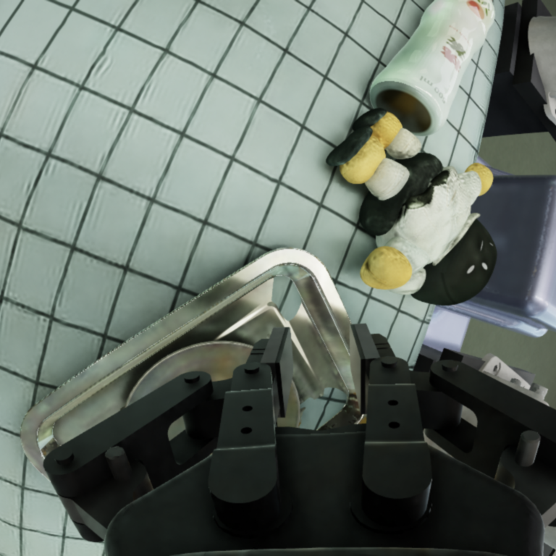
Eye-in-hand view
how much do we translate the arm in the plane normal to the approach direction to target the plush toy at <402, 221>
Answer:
The gripper is lined up with the plush toy at <402, 221> once it moves 5.6 cm to the right and 4.6 cm up.
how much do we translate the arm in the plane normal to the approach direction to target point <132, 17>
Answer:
The gripper is lined up with point <132, 17> once it moves 12.0 cm to the left and 18.6 cm up.
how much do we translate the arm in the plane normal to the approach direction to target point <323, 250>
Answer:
The gripper is lined up with point <323, 250> once it moves 0.3 cm to the right and 2.1 cm up.
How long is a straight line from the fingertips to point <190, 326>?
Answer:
Measured from the fingertips, point <190, 326> is 11.4 cm away.
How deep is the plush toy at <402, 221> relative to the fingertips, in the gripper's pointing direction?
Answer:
The plush toy at <402, 221> lies ahead of the gripper tips, along the gripper axis, by 11.1 cm.
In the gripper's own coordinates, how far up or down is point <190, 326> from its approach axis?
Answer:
In the gripper's own frame, the vertical correction needed to align with point <190, 326> is 1.9 cm down.
